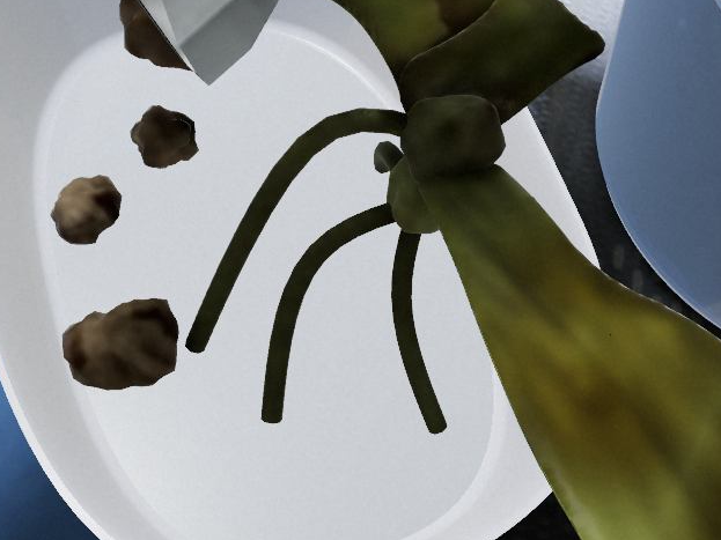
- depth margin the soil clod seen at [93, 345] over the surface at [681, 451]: 6.7 centimeters.
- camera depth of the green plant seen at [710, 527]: 12.4 centimeters.
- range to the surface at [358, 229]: 19.7 centimeters.
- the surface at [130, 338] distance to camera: 19.7 centimeters.
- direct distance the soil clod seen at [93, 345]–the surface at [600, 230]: 14.3 centimeters.
